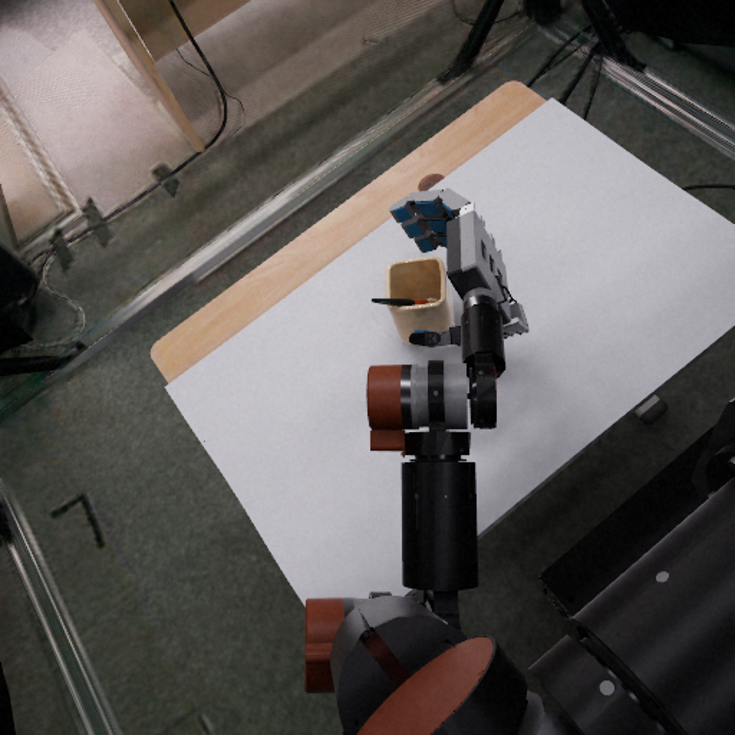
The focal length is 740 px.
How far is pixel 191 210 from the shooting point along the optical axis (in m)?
2.256

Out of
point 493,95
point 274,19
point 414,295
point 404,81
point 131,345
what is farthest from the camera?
point 274,19

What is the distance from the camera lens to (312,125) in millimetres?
2299

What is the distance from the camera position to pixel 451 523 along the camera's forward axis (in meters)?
0.721

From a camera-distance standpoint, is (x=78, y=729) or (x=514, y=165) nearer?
(x=514, y=165)

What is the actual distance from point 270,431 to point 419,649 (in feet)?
1.978

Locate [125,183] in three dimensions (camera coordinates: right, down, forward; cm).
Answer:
(-77.5, -59.1, 237.7)

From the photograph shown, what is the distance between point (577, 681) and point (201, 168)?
2.164m

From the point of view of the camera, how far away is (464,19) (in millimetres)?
2354

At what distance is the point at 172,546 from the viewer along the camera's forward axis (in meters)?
1.776

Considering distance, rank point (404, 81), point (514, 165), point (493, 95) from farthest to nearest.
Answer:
point (404, 81) → point (493, 95) → point (514, 165)

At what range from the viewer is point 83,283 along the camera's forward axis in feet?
7.297

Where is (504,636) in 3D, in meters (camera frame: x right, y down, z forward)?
(0.280, 0.550, 1.517)

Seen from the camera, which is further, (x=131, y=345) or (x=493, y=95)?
(x=131, y=345)

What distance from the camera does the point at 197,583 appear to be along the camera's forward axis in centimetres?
172.0

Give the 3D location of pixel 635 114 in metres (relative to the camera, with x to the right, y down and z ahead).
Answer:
(0.733, -0.694, 2.032)

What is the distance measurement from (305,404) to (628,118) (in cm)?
143.6

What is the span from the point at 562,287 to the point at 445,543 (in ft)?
1.682

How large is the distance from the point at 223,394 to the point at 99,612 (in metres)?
0.906

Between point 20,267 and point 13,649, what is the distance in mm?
1049

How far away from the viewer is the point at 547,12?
2.203 m

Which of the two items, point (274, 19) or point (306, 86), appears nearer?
point (306, 86)

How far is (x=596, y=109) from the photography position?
6.790 ft
